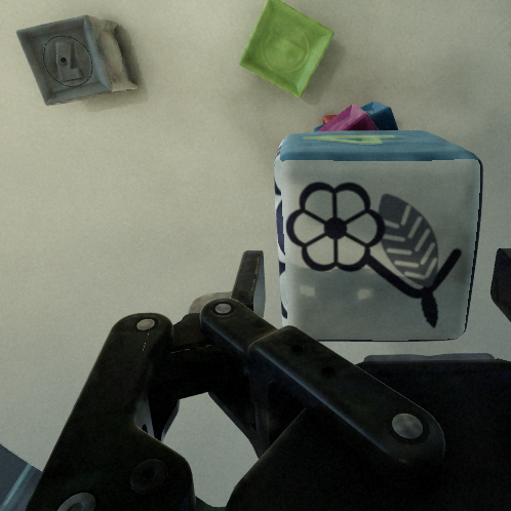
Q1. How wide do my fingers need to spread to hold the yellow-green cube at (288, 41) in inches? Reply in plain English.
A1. 2.1 inches wide.

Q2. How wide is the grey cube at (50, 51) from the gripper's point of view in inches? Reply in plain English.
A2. Best guess: 3.0 inches.

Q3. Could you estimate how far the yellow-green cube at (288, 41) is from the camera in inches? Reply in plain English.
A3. The depth is 12.4 inches.

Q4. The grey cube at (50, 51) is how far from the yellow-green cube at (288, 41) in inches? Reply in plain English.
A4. It comes to 7.0 inches.

